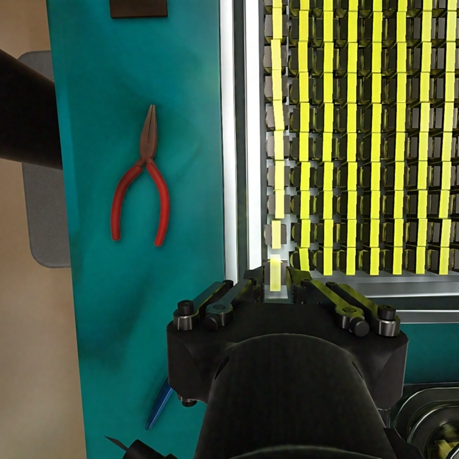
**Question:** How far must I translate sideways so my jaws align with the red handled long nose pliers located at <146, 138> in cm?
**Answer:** left 11

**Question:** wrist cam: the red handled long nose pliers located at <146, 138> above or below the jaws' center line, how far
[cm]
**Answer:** up 10

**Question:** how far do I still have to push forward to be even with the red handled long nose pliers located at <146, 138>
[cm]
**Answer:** 5

